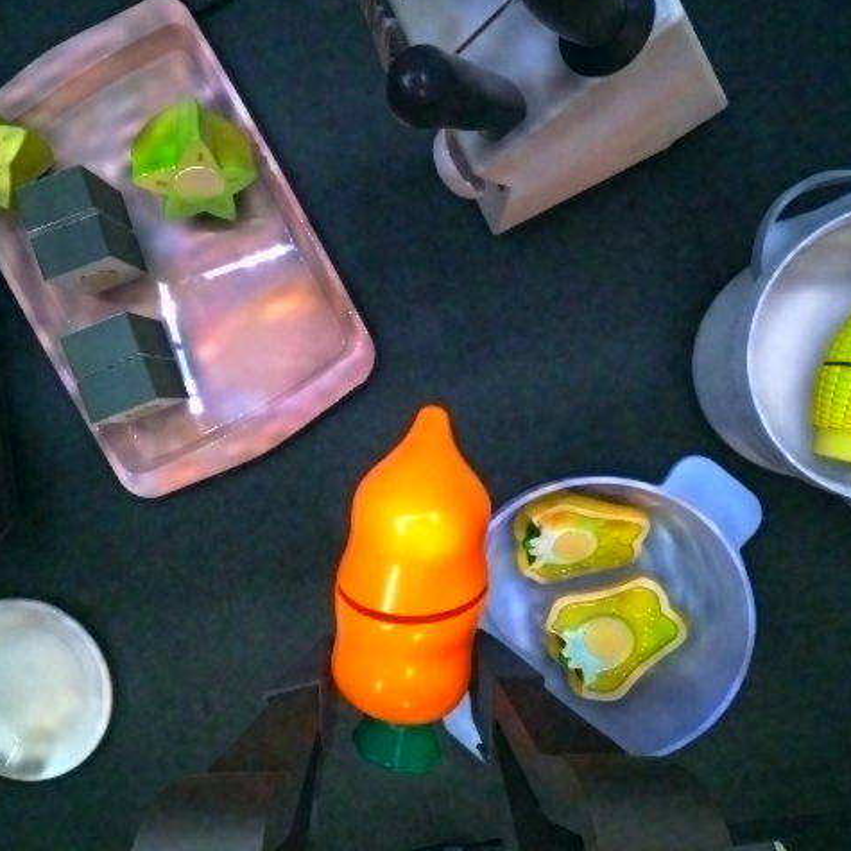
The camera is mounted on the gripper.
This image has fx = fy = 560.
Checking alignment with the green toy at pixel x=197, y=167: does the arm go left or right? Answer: left
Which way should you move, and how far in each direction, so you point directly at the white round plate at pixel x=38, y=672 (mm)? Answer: left by 191 / down by 104
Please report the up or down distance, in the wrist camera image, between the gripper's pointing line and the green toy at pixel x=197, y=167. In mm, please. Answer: up by 153
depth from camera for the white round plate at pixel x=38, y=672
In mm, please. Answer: 306
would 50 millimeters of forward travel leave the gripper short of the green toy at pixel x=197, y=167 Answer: Yes
